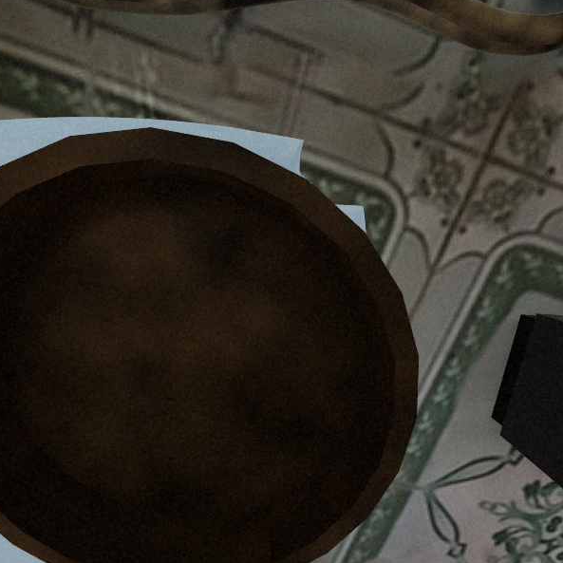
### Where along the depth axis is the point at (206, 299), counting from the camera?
0.077 m

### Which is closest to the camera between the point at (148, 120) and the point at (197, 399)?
The point at (197, 399)

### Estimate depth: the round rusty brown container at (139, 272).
0.075 m

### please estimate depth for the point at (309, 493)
0.084 m

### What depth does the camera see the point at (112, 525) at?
0.079 m

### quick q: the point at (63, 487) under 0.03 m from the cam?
Nope

